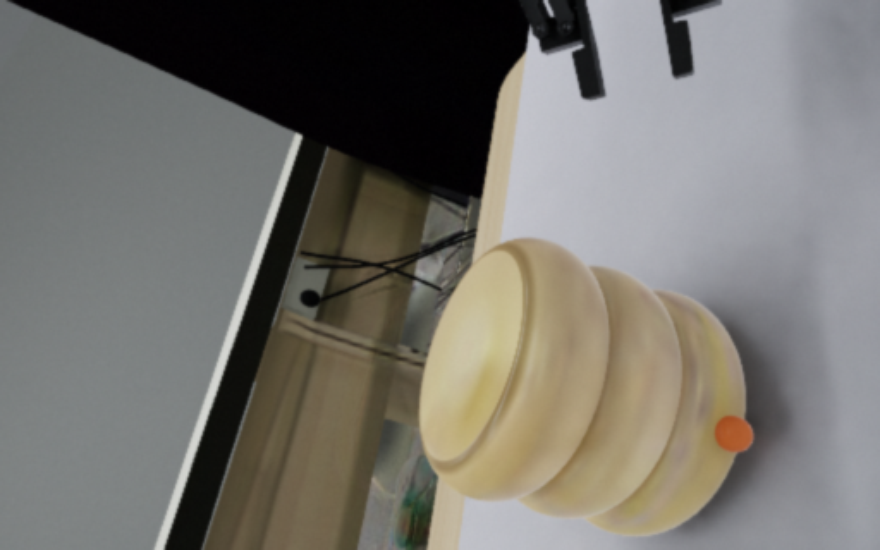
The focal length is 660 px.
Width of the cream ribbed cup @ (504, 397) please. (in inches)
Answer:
It's about 4.9 in across.
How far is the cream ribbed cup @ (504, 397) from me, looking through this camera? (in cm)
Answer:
About 21.6 cm from the camera.
